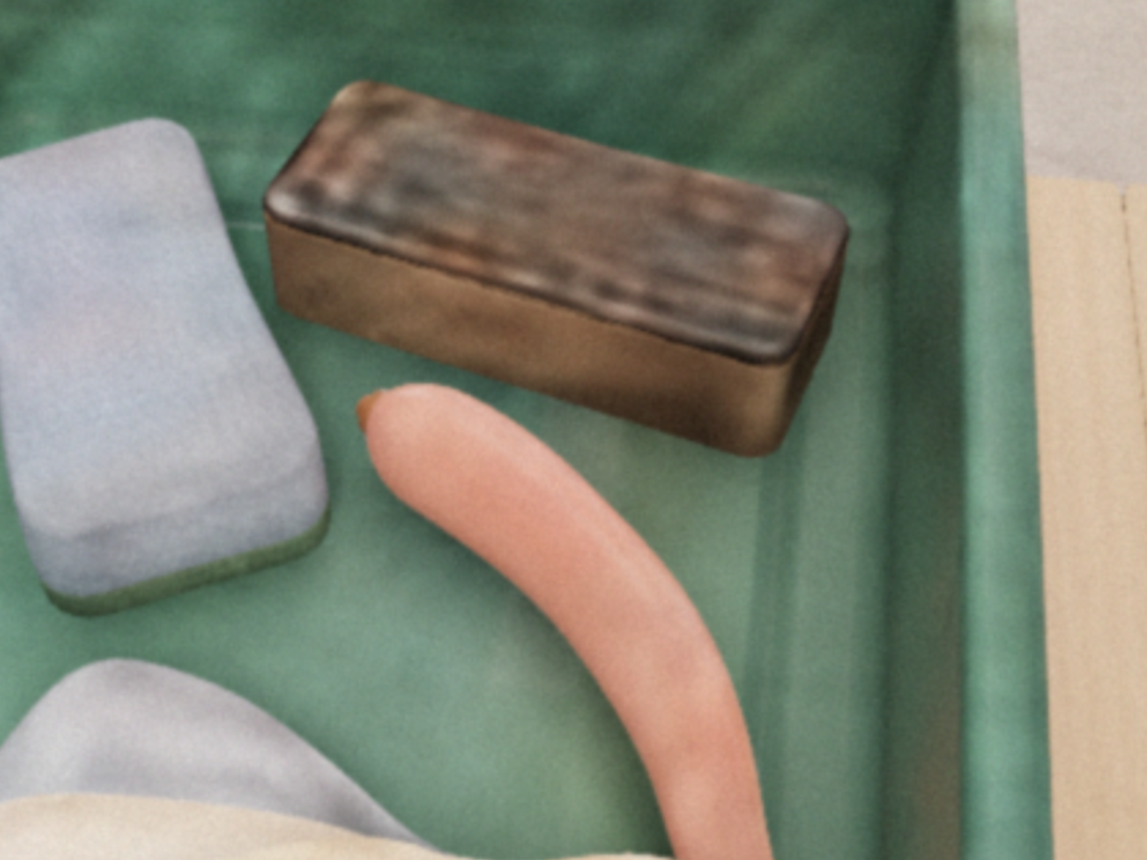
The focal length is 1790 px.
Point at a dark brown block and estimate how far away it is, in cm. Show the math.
Location: (485, 228)
Endpoints: (279, 171), (826, 343)
Apparent size = √((826 − 279)² + (343 − 171)²) = 573 px
True size ≈ 12.6 cm
Distance from the camera = focal length × true size ÷ apparent size = 1790 × 12.6 ÷ 573 = 39.4 cm
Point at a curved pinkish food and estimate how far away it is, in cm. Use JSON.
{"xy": [707, 817], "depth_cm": 31.3}
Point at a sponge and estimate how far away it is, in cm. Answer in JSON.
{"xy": [195, 480], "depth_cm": 35.2}
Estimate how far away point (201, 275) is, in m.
0.39
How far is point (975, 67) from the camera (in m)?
0.36
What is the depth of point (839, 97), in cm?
41.9
